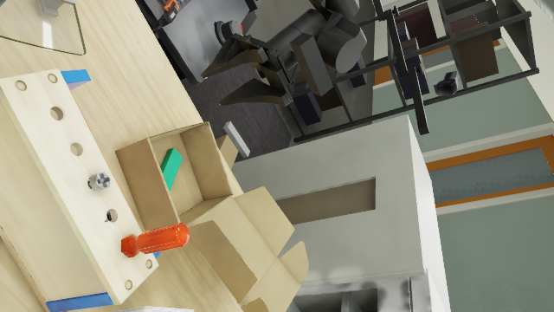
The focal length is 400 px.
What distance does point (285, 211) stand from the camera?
70.01 inches

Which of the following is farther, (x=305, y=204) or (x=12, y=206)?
(x=305, y=204)

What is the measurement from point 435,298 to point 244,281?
0.928m

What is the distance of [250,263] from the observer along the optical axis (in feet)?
2.214

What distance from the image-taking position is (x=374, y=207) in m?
1.545

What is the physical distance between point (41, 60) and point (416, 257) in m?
1.156

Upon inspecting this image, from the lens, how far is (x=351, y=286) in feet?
4.406

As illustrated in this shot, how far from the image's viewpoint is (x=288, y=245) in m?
1.584

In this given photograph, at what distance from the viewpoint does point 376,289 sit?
1354mm

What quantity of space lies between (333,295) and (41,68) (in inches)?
47.45

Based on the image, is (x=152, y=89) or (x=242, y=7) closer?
(x=152, y=89)

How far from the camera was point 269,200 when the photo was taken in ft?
2.538

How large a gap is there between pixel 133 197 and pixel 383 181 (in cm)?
119.5

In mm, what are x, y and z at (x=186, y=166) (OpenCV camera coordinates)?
(-174, 21, 760)

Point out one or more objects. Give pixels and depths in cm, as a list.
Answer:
- red toy screwdriver [152, 237]: 41.3 cm
- cardboard box [241, 236]: 70.4 cm
- grey toy bolt [101, 183]: 42.4 cm

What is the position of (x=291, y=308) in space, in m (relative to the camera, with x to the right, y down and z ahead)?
(0.053, 0.571, 1.478)

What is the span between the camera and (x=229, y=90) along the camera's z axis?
2.586m

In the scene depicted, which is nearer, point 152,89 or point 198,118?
point 152,89
